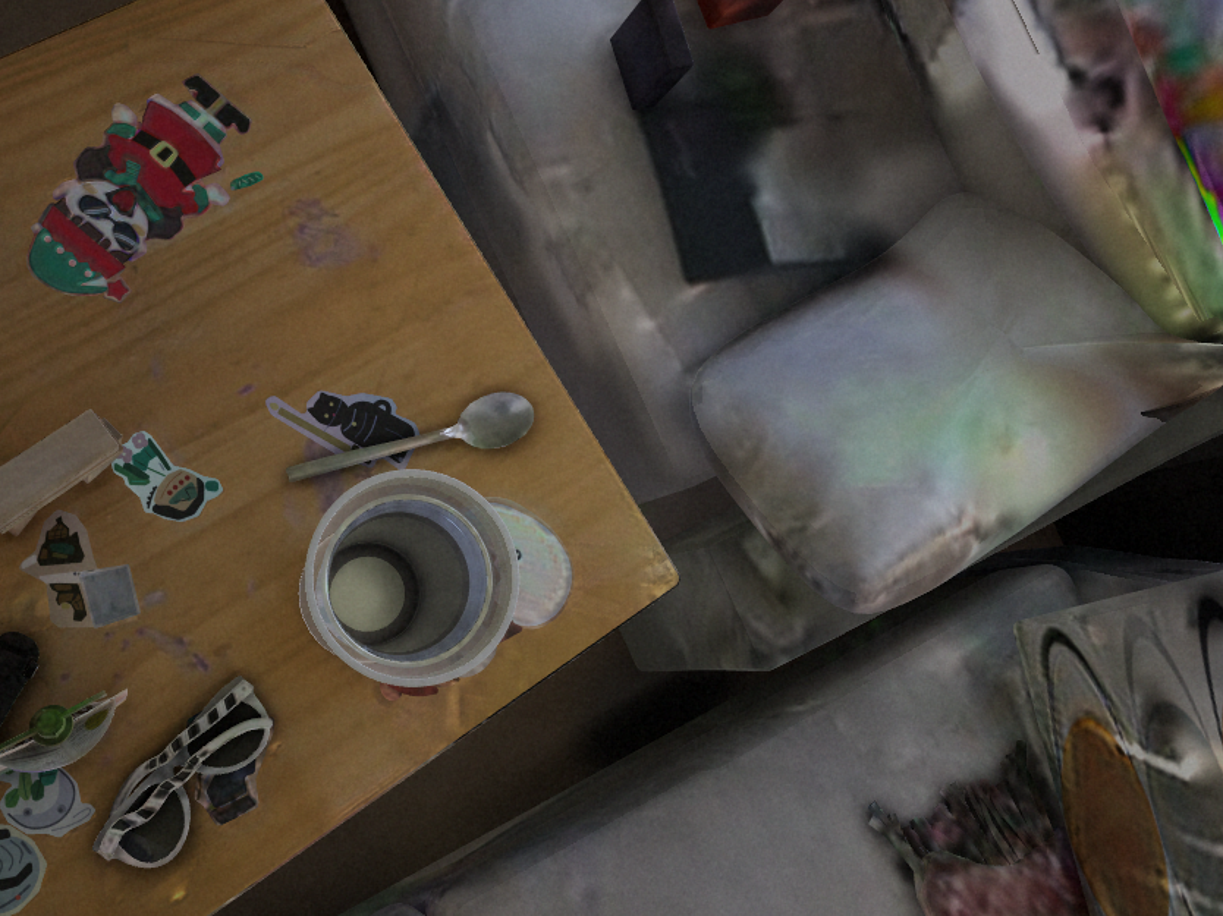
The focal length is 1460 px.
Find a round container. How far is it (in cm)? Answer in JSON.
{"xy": [433, 563], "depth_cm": 89.2}
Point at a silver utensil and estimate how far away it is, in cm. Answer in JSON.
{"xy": [472, 427], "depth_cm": 96.0}
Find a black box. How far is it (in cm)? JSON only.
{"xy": [656, 31], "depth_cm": 159.4}
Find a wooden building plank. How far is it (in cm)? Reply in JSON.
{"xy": [10, 488], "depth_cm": 74.3}
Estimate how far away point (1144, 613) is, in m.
1.60
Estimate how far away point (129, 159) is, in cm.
90.9
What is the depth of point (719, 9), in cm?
171.4
